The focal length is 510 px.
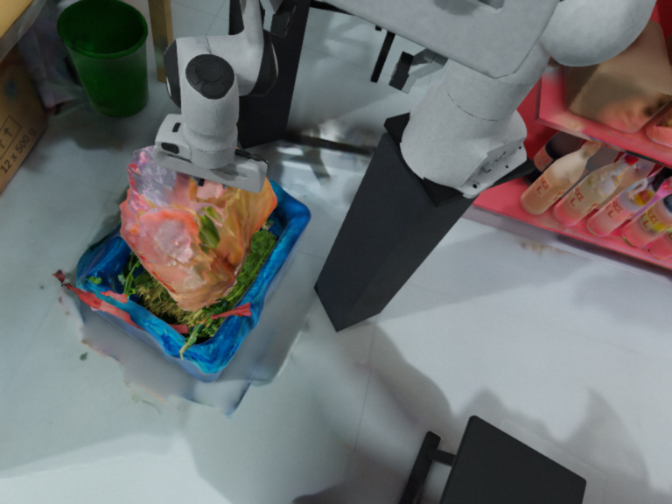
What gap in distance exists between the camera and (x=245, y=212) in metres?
1.103

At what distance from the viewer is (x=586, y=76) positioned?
113.0 cm

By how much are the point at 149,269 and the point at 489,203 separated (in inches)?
39.01

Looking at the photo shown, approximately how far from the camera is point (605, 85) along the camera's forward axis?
110.4 cm

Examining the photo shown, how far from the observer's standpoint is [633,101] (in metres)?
1.124

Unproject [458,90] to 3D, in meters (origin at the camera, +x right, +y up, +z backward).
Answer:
(0.162, 0.213, -0.670)

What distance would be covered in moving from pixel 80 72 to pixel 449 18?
54.56 inches

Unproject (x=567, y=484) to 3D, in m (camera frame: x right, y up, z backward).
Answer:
(0.472, -0.474, -1.038)

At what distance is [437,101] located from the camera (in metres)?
0.720

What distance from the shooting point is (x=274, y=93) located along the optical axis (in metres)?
1.406

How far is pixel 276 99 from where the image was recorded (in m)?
1.432

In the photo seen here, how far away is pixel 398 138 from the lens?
81.8cm

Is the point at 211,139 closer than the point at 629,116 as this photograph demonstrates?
Yes

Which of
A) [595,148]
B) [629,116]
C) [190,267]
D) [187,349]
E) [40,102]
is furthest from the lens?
[40,102]

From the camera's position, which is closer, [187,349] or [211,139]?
[211,139]

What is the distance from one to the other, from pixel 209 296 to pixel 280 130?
714 millimetres

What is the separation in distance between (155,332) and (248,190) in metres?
0.361

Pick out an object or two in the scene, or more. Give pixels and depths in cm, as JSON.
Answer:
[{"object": "sauce bottle", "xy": [583, 199], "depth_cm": 142.5}, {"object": "green bin", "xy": [113, 90], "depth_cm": 141.2}]
